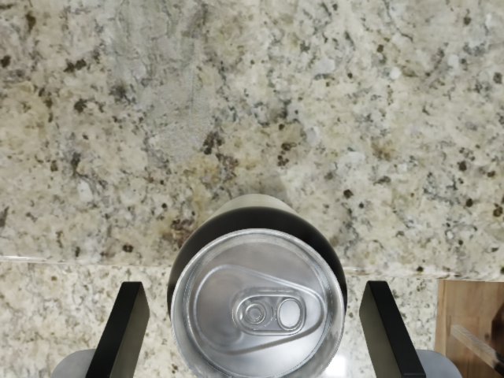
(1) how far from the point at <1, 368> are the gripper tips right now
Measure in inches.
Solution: 14.5 inches
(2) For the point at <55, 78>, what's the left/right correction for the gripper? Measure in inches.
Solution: left by 5.3 inches
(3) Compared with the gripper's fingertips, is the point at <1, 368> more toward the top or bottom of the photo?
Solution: bottom
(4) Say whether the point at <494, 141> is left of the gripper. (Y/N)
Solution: N
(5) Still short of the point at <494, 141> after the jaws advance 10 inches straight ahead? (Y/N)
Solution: N
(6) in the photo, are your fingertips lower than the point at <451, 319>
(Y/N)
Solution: N
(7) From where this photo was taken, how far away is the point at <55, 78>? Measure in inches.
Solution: 8.8 inches
